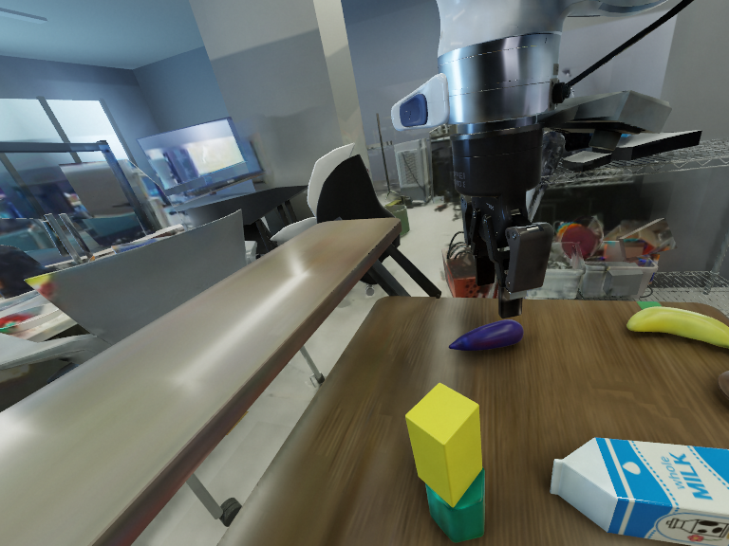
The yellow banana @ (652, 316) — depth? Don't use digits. two hundred seventy-eight millimetres
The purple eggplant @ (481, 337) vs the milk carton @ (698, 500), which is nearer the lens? the milk carton
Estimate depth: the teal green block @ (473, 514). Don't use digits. one hundred seventy-three millimetres
